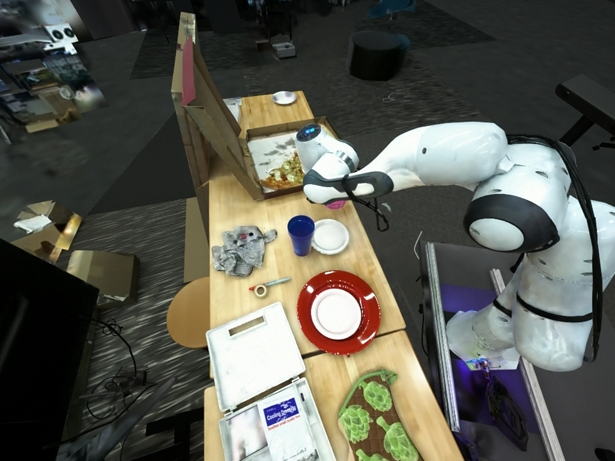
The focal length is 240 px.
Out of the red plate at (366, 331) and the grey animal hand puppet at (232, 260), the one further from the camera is the grey animal hand puppet.
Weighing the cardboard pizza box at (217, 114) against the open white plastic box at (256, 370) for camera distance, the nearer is the open white plastic box.
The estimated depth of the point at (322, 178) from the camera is 58.5 cm.
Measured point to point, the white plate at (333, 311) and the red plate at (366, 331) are 11.3 cm apart.
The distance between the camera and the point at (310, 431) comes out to 56.0 cm.
